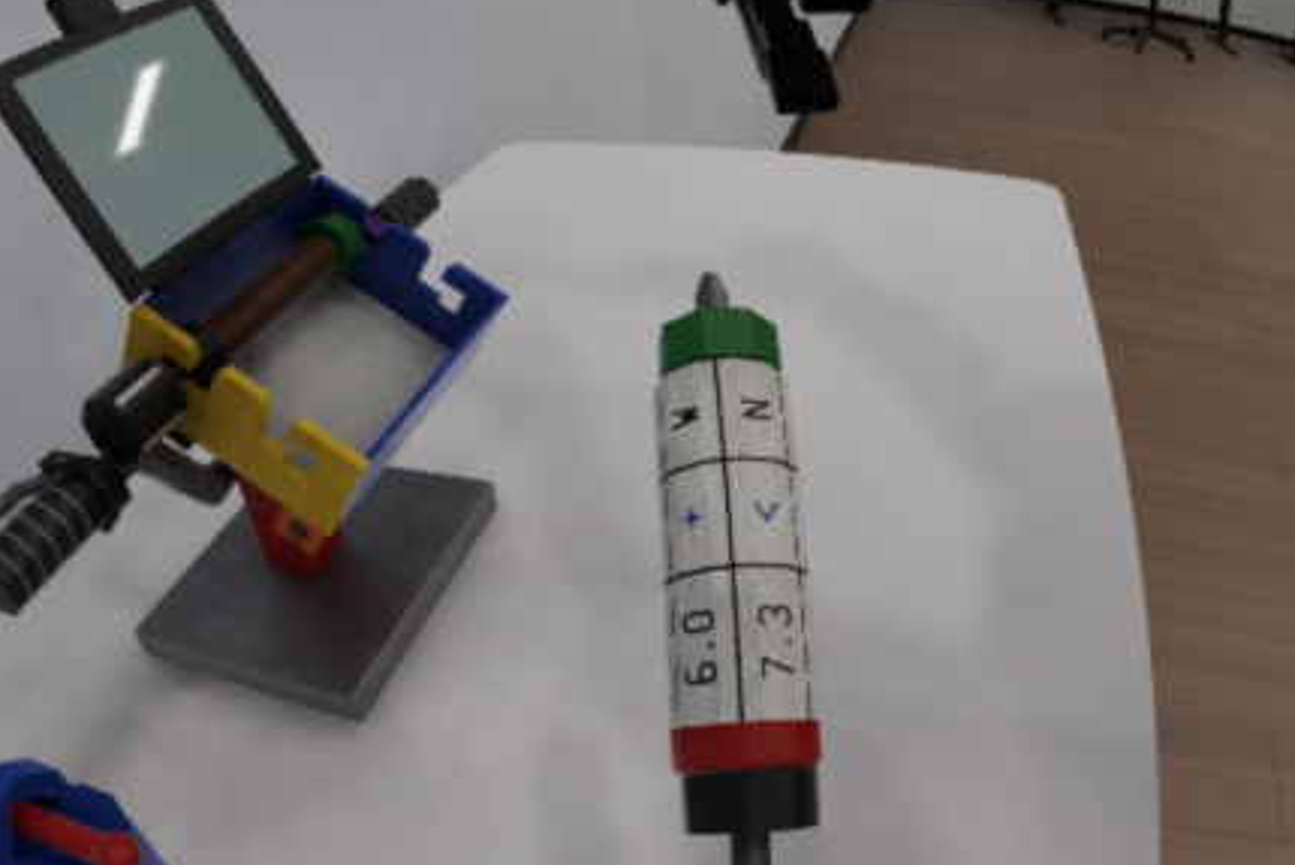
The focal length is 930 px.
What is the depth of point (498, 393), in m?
0.580
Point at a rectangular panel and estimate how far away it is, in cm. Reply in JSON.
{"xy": [106, 140], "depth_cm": 29.2}
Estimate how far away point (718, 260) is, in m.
0.694
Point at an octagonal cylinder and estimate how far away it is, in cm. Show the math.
Position in the image: (730, 417)
Opposite edges: (663, 569), (806, 560)
Apparent span = √((806 - 663)² + (569 - 560)²) = 143 px
True span ≈ 2.9 cm
Distance = focal length × true span / apparent span = 930 × 2.9 / 143 = 18.9 cm
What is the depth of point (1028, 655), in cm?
36.6
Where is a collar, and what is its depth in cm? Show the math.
Position in the image: (679, 351)
Opposite edges: (656, 347), (776, 335)
Apparent span = √((776 - 656)² + (347 - 335)²) = 121 px
True span ≈ 2.7 cm
Distance = focal length × true span / apparent span = 930 × 2.7 / 121 = 20.8 cm
